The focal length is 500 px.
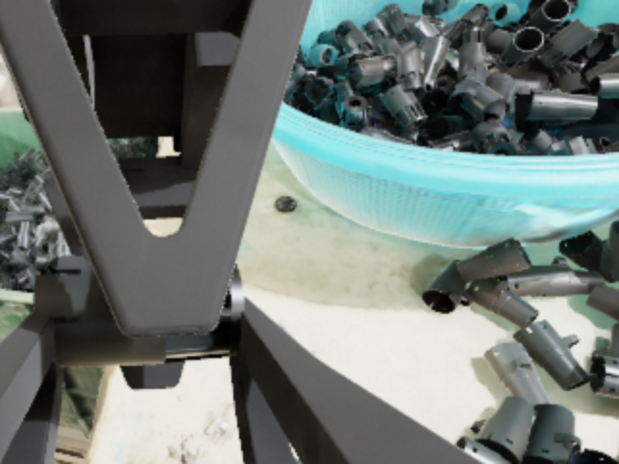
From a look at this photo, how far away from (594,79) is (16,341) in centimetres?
56.0

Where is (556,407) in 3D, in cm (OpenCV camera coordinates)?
(14.4, 11.4, 39.5)

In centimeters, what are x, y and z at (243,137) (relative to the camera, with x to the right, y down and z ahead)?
(-1.2, -1.5, 8.3)

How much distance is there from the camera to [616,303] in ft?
1.488

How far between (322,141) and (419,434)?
31.7 centimetres

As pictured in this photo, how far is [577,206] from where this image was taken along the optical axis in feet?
1.375

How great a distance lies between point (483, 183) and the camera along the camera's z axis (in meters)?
0.350

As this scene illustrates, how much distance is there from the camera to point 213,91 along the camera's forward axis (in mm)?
137

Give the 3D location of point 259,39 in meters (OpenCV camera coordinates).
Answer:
(-0.010, -0.032, 0.085)

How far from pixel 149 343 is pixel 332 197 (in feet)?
1.280

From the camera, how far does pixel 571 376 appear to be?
411mm

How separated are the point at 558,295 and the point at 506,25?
342mm

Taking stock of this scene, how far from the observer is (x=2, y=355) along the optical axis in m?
0.069

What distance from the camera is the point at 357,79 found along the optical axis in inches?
20.52

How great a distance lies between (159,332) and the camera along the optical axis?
0.072m

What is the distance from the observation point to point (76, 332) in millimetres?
89

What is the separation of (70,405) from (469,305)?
0.624 m
